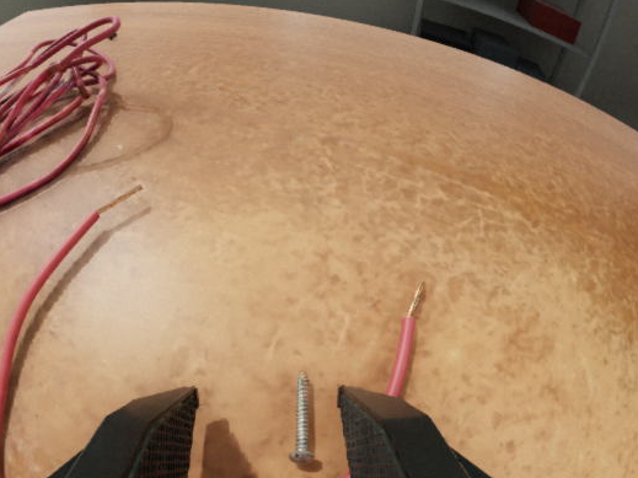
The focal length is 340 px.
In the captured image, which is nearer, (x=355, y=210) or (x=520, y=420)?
(x=520, y=420)

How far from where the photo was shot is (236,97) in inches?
6.05

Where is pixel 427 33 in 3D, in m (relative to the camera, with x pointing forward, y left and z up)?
(1.541, -0.614, 1.057)

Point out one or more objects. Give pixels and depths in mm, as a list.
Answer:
- silver screw [303, 387]: 78 mm
- red wire [7, 350]: 64 mm

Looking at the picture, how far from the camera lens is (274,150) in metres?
0.132

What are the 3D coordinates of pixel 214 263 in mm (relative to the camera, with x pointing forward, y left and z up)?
(99, 31, -8)

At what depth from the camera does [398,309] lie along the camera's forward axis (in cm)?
9.8

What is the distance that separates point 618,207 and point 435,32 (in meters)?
1.859

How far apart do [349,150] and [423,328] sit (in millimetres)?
77

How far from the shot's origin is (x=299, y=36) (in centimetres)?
21.1

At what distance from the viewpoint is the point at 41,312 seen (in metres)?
0.078

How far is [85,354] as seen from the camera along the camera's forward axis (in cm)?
7.5

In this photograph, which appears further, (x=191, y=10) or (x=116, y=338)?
(x=191, y=10)

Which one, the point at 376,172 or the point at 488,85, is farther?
the point at 488,85

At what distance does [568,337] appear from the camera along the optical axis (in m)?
0.096

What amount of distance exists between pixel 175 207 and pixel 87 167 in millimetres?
48

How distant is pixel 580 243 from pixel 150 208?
0.175 m

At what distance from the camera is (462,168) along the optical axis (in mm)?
140
